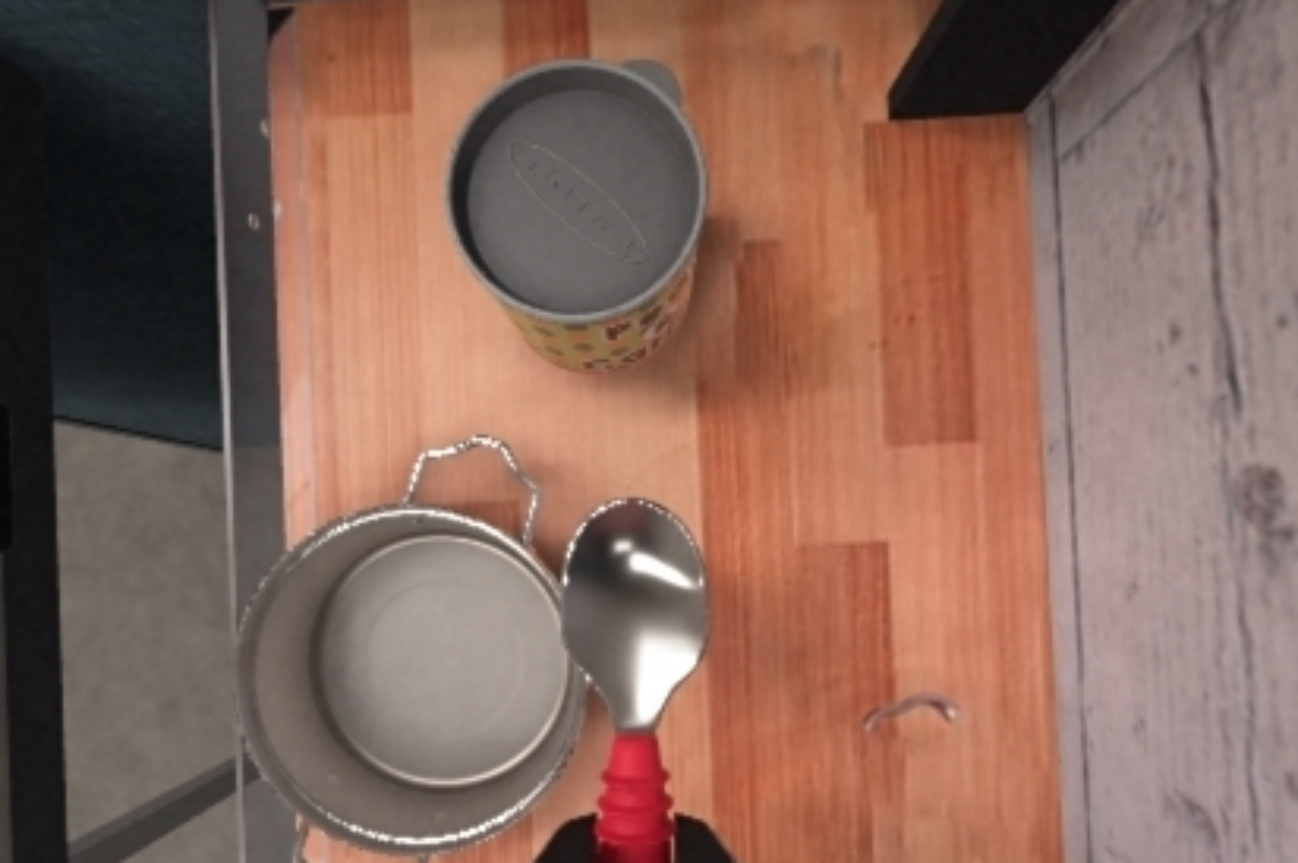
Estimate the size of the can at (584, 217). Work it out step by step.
Real size ~ 6.7 cm
Edges: (448, 217), (705, 217)
Apparent size = 705 - 448 = 257 px
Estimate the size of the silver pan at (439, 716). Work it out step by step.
Real size ~ 11.0 cm
Edges: (314, 532), (520, 818)
Apparent size = sqrt((520 - 314)**2 + (818 - 532)**2) = 352 px
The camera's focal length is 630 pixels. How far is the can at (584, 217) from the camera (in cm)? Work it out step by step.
Distance from the camera = focal length * real size / apparent size = 630 * 6.7 / 257 = 16.4 cm
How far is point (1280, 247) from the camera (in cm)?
13.3
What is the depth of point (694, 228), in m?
0.16
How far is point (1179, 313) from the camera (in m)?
0.16
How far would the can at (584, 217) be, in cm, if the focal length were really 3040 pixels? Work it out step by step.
Distance from the camera = focal length * real size / apparent size = 3040 * 6.7 / 257 = 79.3 cm
